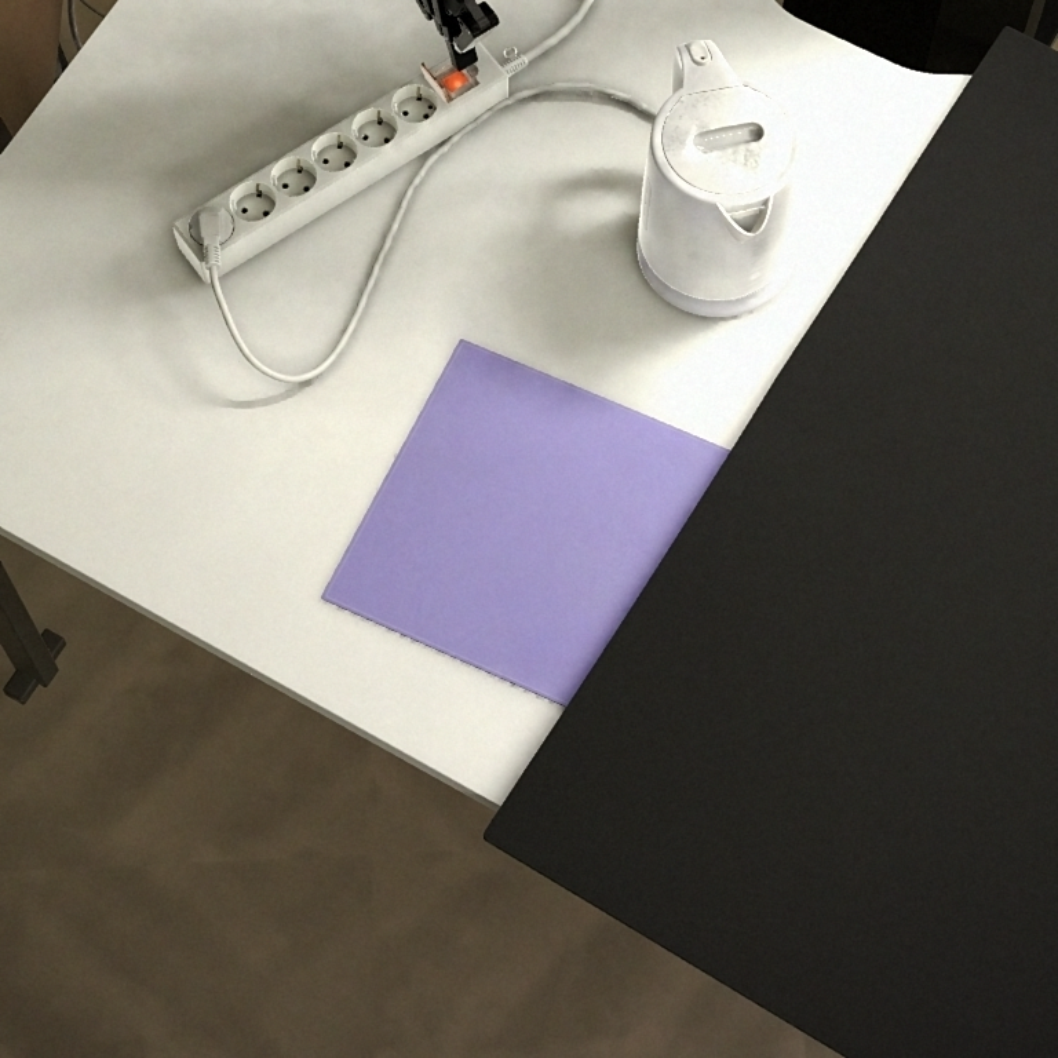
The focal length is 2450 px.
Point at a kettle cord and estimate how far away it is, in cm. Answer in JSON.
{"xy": [462, 131], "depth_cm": 216.5}
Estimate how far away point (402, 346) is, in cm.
208.8
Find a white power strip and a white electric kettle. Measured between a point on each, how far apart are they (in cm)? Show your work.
White power strip: pixel (331, 163), depth ≈ 213.3 cm
White electric kettle: pixel (743, 143), depth ≈ 195.3 cm
Offset in the image plane ≈ 34.3 cm
Depth offset = 213.3 - 195.3 = 18.0 cm
Distance = sqrt(offset in the image plane^2 + depth offset^2) = sqrt(34.3^2 + 18.0^2) = 38.7 cm
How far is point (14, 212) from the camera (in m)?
2.14
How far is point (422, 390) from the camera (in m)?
2.07
